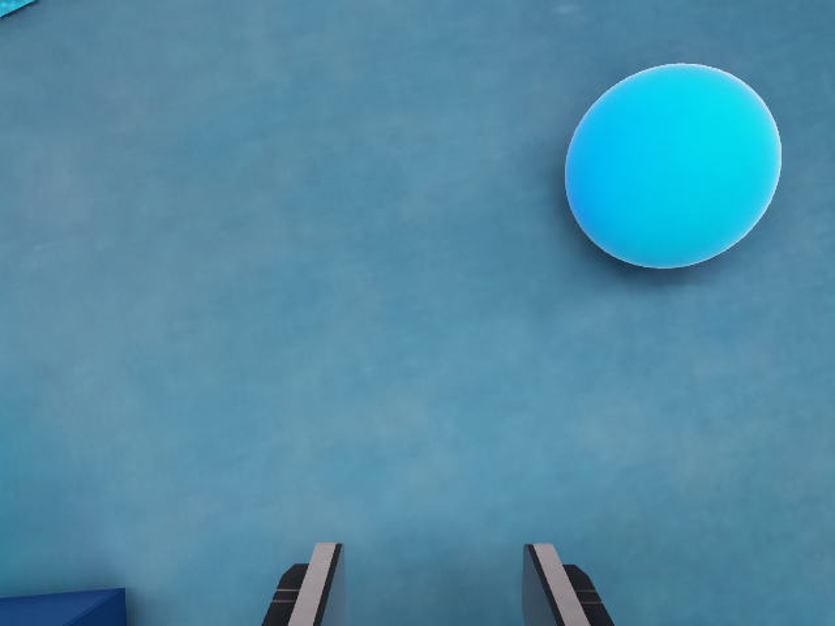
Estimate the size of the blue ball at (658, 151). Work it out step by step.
Real size ≈ 5.8 cm
Opposite edges: (602, 95), (743, 235)
Size in the image = √((743 − 602)² + (235 − 95)²) = 199 px
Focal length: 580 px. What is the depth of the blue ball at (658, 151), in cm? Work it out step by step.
Depth = focal length × real size / size in the image = 580 × 5.8 / 199 = 16.9 cm
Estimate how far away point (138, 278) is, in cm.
21.0
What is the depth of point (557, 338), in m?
0.21
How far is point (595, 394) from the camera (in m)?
0.21
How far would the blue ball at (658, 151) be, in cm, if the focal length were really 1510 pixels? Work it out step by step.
Depth = focal length × real size / size in the image = 1510 × 5.8 / 199 = 44.0 cm
